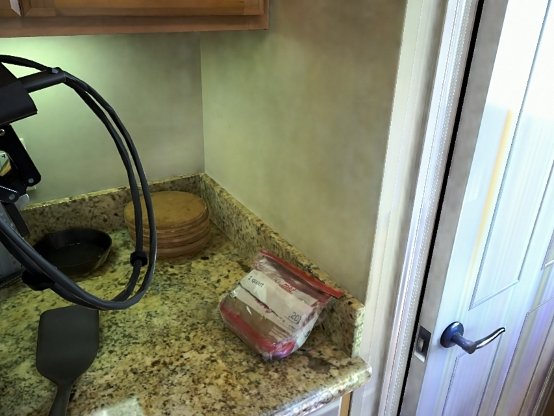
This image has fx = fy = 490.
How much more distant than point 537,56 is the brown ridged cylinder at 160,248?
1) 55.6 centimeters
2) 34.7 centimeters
2)
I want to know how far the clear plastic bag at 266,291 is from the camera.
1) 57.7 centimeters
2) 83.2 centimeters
2)
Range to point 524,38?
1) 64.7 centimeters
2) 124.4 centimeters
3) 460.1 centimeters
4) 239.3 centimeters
1)
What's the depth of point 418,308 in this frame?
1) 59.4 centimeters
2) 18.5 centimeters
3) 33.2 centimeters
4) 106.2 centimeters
4)
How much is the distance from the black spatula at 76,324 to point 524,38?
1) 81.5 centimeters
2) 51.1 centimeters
1)
